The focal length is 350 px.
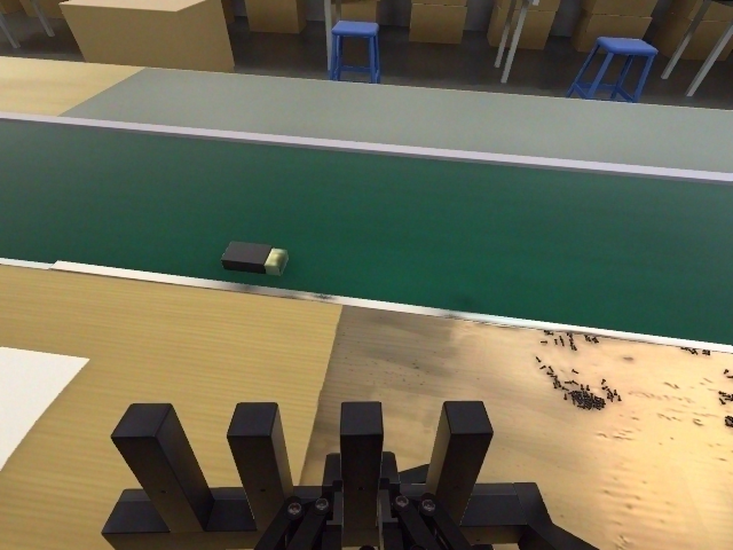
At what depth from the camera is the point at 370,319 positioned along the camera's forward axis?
15.00 inches

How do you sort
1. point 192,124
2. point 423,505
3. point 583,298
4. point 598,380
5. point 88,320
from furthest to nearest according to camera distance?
point 192,124, point 583,298, point 88,320, point 598,380, point 423,505

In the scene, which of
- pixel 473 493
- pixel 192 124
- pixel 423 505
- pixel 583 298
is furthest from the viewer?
pixel 192 124

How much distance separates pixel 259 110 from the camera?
75.7cm

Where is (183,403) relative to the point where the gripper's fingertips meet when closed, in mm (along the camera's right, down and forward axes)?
(-156, 25, 143)

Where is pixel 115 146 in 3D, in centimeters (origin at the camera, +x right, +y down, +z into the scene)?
(-45.9, -23.5, 64.1)

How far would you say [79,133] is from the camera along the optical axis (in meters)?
0.672

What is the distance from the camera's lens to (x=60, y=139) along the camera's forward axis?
653 mm

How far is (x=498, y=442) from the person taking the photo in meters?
0.295

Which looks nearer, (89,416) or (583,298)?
(89,416)

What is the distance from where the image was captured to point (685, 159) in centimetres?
65.4

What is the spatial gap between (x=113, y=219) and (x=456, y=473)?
549 mm

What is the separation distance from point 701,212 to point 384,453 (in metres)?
0.667

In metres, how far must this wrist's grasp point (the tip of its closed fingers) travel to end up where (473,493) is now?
0.067

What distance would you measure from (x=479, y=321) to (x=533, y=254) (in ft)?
0.497

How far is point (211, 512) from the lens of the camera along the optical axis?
173mm

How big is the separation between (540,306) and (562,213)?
0.679 ft

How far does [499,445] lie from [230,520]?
218 mm

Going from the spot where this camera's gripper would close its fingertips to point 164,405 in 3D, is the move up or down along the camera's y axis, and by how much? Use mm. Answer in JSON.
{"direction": "up", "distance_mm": 37}

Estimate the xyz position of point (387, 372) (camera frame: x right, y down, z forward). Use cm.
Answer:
(2.0, 9.4, 33.7)

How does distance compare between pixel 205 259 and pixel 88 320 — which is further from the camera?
pixel 205 259

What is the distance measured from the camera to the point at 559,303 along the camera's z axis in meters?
0.410

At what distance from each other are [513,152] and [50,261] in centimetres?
73.0

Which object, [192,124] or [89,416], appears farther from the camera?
[192,124]

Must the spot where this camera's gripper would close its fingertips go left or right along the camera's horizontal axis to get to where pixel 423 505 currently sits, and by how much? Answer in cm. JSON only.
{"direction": "right", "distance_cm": 2.4}

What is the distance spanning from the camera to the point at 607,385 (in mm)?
334

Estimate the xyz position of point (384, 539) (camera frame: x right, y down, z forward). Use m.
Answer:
(0.006, 0.092, 0.122)
